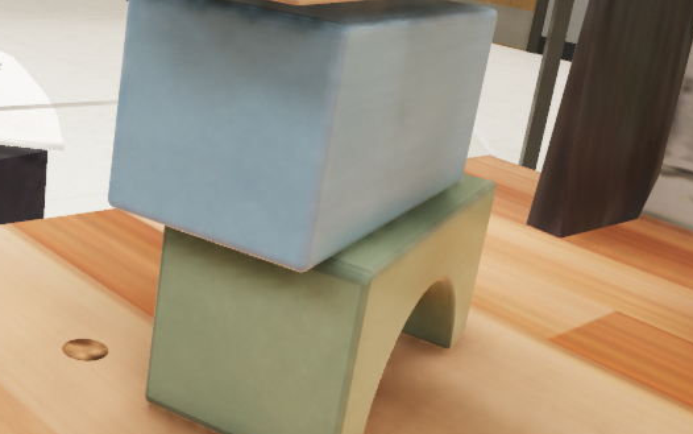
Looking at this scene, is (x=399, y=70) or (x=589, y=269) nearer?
(x=399, y=70)

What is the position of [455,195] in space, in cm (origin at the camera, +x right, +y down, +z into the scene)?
(1.7, -0.3, 15.5)

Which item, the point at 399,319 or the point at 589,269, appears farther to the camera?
the point at 589,269

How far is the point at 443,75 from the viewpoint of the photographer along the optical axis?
0.449 ft

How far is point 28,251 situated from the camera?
0.580 feet

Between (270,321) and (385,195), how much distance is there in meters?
0.02

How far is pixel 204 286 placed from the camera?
12.5cm

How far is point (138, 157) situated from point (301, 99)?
24 millimetres

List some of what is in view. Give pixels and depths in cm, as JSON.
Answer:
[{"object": "blue rectangular block", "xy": [216, 149], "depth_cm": 11.1}]

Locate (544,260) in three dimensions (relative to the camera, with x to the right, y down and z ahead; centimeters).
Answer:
(4.5, 1.0, 22.6)

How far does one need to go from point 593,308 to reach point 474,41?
0.08 metres

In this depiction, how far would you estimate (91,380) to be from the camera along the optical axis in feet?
0.45

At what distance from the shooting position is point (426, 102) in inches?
5.24

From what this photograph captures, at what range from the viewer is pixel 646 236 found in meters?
0.26

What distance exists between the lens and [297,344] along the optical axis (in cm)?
12.1

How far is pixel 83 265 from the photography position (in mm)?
175

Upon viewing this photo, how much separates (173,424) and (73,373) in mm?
18
